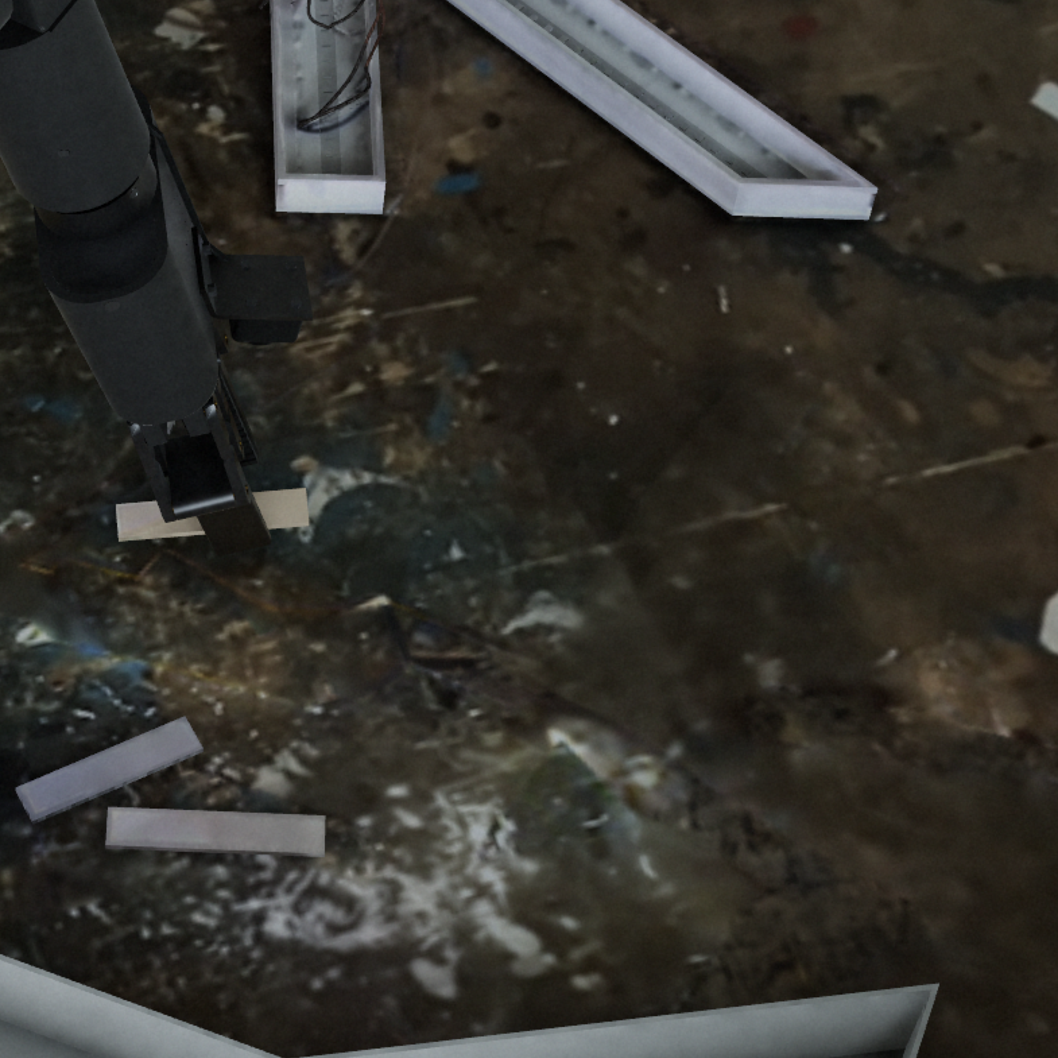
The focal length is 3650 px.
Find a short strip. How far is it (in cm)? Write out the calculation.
Position in the image: (55, 789)
Opposite edges: (24, 805), (195, 733)
Size in the image = √((195 - 24)² + (805 - 733)²) = 186 px
True size ≈ 6.9 cm
Depth = focal length × true size / size in the image = 3650 × 6.9 / 186 = 135.4 cm
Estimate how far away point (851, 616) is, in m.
1.397
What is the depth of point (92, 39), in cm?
114.1
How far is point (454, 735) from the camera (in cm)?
135.6
